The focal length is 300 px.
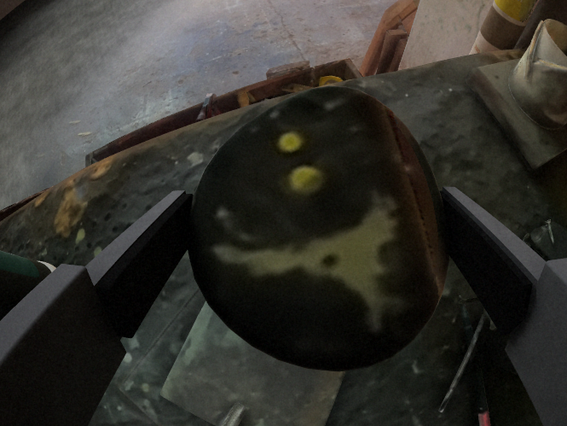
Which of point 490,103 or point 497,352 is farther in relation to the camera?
point 490,103

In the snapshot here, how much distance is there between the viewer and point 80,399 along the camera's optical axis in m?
0.034

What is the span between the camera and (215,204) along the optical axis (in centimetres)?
7.7

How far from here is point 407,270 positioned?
0.066m

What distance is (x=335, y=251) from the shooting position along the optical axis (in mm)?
70

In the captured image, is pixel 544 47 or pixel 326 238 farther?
pixel 544 47

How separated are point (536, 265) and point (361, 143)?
5.3 cm

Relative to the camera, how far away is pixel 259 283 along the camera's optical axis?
6.9cm

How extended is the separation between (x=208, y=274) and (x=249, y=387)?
4.54 inches

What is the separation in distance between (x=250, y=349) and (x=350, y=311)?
0.113 metres

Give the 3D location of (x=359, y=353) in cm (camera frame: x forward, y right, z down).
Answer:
(6.1, 1.7, 3.2)

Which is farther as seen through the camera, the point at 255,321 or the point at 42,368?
the point at 255,321

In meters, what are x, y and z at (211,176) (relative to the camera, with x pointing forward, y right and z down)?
(0.080, -0.019, -0.010)

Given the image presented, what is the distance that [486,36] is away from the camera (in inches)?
9.91

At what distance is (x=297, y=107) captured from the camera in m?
0.084

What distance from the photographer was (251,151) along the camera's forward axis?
0.265 ft
